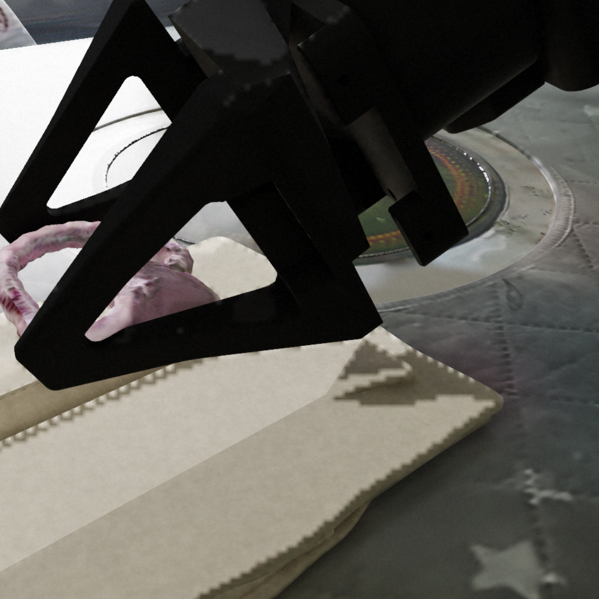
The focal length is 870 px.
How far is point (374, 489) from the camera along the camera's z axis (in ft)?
0.839

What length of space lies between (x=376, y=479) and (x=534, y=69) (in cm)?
12.4

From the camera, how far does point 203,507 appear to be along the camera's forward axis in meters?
0.243

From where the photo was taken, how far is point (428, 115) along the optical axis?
215 millimetres

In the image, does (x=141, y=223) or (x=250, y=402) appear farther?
(x=250, y=402)

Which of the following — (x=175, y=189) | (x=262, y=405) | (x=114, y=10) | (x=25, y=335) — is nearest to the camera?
(x=175, y=189)

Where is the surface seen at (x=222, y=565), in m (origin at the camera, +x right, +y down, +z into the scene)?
(-0.020, 0.069, 0.227)

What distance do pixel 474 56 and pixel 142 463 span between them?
0.476 ft

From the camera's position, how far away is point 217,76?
0.581 ft

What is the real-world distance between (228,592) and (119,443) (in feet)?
0.197

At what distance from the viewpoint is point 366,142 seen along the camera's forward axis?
0.707 feet

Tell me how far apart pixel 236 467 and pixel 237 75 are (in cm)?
12.6

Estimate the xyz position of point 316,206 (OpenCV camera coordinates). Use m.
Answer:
(0.003, -0.019, 0.180)

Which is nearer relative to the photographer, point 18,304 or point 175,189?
point 175,189

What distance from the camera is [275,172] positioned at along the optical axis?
173mm

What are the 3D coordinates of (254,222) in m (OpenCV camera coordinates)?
(-0.010, -0.017, 0.188)

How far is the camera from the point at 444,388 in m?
0.296

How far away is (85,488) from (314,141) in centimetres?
12.7

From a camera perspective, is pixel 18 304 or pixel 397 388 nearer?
pixel 18 304

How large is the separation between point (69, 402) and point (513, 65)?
0.552ft

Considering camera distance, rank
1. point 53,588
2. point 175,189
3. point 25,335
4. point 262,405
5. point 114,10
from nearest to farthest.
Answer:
point 175,189, point 25,335, point 53,588, point 114,10, point 262,405

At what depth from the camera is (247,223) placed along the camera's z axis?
18.8 centimetres

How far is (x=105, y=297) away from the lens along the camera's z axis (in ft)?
0.627
